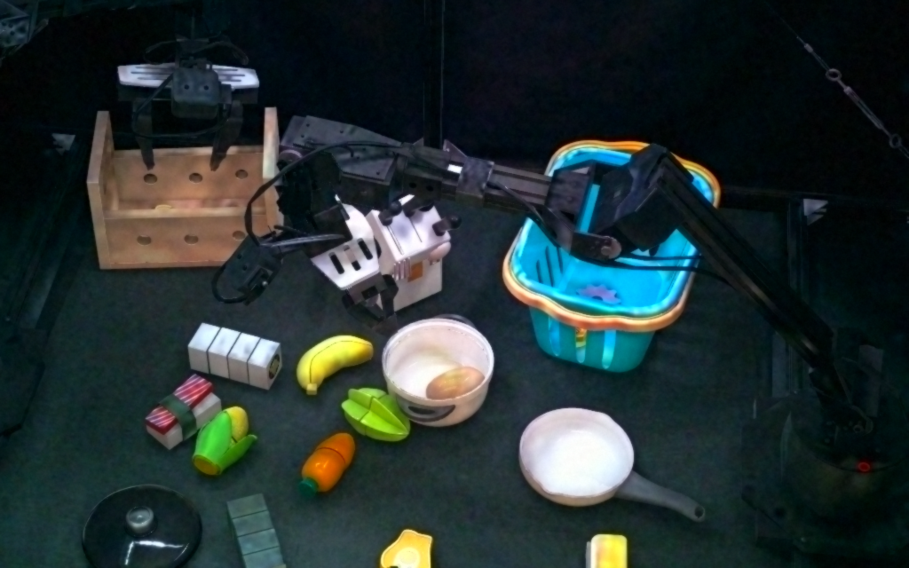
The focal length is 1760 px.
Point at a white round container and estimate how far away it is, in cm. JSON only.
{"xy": [454, 349], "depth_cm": 190.4}
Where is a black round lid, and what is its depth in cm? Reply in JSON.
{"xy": [124, 514], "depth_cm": 173.8}
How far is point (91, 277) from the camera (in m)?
1.996
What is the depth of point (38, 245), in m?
2.006
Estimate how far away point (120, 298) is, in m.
1.974
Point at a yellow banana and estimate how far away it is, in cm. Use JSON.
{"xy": [328, 357], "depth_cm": 187.1}
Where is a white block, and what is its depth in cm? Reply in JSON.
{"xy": [224, 343], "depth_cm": 187.7}
